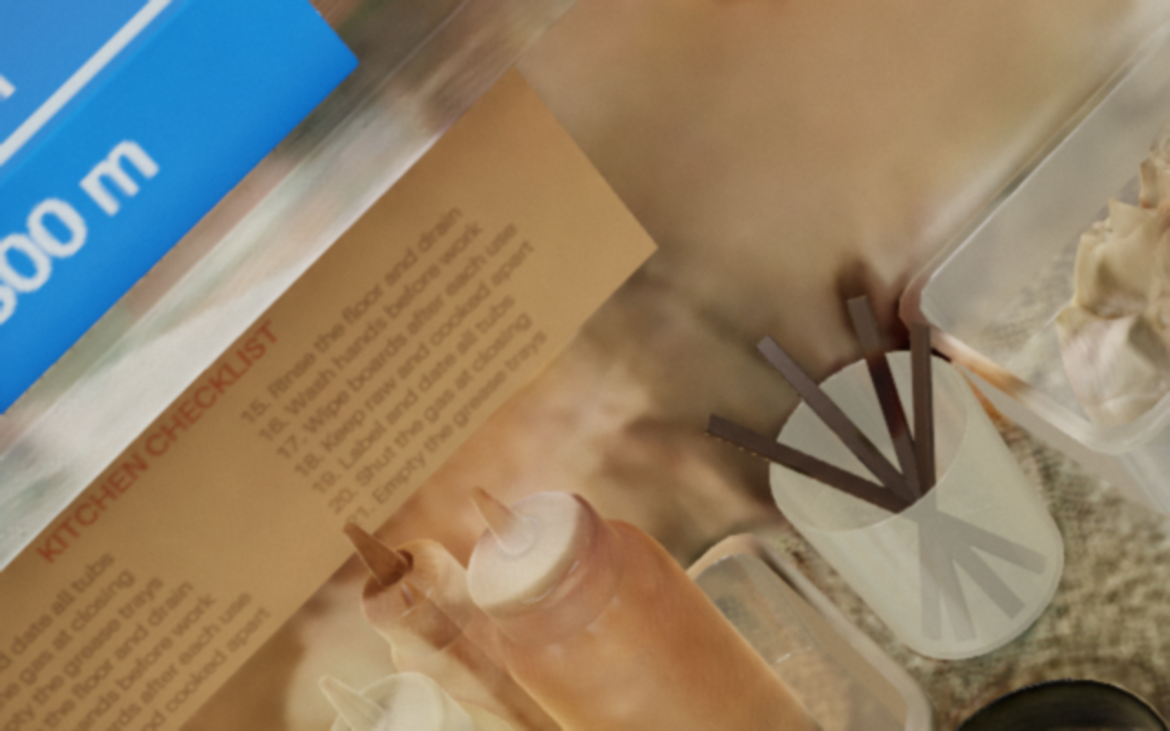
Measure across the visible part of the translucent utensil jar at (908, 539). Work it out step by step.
Physical size: about 8.0 cm
Edge pixels: (846, 582), (1018, 466)
Size in pixels = sqrt((1018 - 846)^2 + (582 - 466)^2) = 207 px
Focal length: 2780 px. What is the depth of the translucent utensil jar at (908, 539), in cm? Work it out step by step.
Distance from the camera = focal length * physical size / size in pixels = 2780 * 8.0 / 207 = 107.4 cm
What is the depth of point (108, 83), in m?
0.832
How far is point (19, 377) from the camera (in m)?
0.856
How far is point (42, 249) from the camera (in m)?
0.842
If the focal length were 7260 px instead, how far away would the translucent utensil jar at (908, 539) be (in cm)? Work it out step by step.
Distance from the camera = focal length * physical size / size in pixels = 7260 * 8.0 / 207 = 280.6 cm
